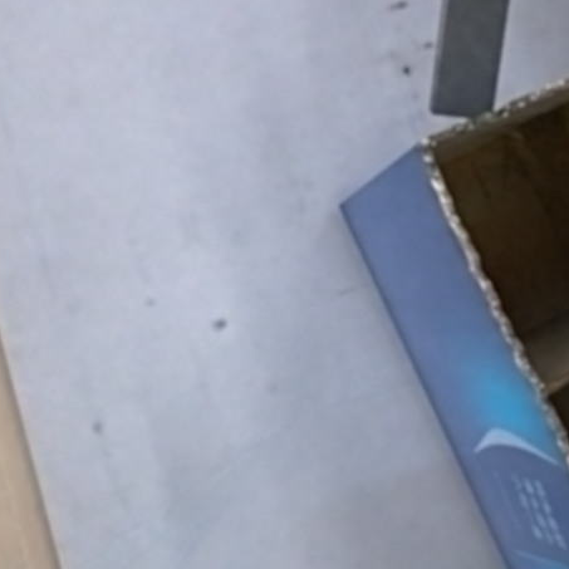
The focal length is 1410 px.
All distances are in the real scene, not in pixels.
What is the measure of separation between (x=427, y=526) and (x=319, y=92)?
205mm

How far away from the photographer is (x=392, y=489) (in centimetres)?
64.1

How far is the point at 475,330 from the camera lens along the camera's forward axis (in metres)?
0.52

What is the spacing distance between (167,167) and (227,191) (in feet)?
0.10

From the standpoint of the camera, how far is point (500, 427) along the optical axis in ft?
1.79

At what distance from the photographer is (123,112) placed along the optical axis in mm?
635

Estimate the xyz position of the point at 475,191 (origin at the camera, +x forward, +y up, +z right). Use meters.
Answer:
(0.652, 0.043, 0.089)

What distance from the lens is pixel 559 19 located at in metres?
0.67

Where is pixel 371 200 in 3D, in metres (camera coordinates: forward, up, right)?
(0.584, 0.035, 0.036)

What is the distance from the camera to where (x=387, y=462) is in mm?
641

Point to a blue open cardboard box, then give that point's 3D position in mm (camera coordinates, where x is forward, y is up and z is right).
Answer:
(557, 235), at (654, 23, 128)

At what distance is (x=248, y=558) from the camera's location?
628 millimetres

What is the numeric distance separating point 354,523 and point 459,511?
4.9 centimetres

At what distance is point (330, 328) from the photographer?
25.27 inches
